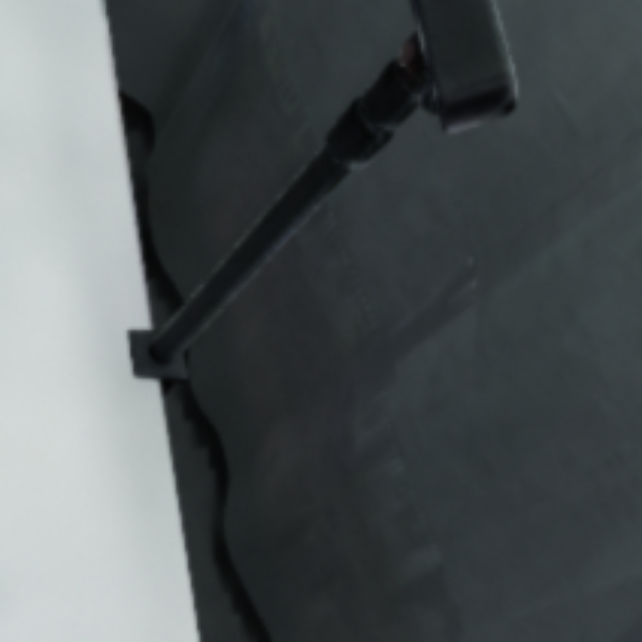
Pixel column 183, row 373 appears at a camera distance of 79.3 cm.
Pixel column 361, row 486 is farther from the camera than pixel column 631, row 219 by 29.5 cm.
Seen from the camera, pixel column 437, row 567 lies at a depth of 118.3 cm.
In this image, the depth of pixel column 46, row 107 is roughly 88.2 cm.
